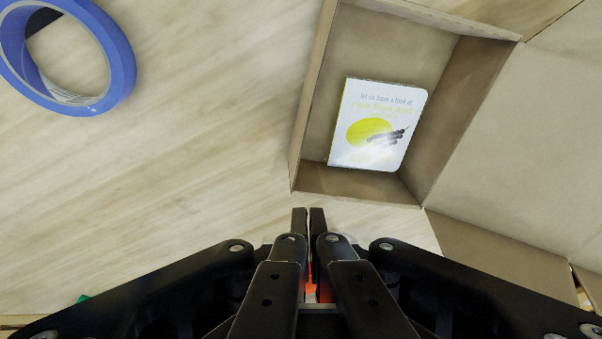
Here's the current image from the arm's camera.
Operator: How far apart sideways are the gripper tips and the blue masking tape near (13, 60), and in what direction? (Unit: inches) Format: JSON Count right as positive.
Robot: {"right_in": -9.7}
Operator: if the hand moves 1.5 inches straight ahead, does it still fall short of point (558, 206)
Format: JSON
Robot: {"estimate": true}
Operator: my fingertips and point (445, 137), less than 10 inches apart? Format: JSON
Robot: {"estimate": true}
